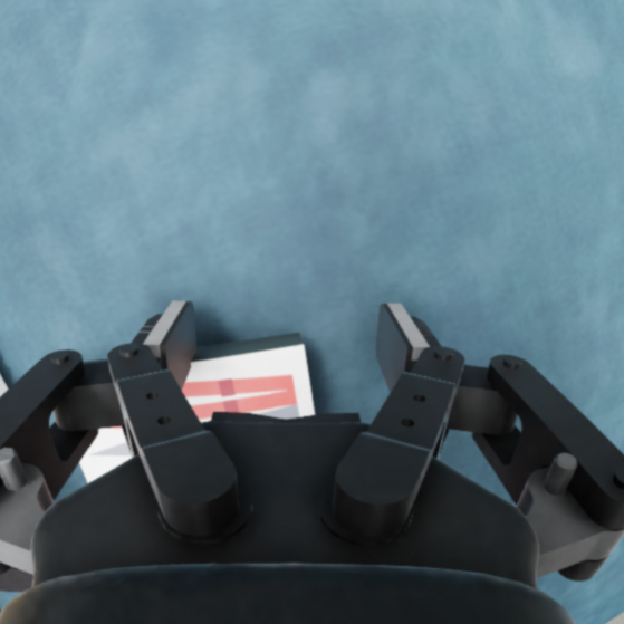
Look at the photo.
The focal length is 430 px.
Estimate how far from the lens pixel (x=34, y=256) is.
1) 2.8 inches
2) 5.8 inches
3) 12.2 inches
2

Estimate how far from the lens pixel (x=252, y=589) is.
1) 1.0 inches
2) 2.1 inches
1

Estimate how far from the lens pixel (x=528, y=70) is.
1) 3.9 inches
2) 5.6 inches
2

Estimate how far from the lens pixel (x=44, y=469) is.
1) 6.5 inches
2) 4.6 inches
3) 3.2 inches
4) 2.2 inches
3

